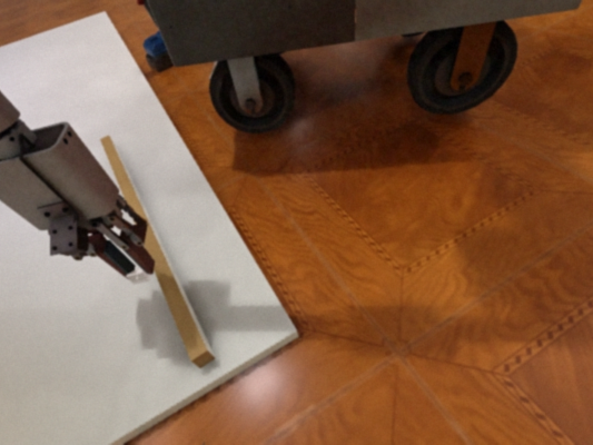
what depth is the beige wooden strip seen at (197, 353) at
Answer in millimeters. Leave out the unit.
354
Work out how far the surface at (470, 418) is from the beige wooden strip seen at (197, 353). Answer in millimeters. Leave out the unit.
291
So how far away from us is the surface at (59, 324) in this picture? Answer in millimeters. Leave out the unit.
430
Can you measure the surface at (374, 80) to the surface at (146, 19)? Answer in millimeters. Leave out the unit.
1147
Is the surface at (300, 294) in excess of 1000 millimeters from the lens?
no
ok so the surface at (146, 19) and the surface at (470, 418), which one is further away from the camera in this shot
surface at (146, 19)
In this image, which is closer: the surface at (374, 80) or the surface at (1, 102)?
surface at (1, 102)
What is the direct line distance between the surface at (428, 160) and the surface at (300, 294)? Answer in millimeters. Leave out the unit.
334
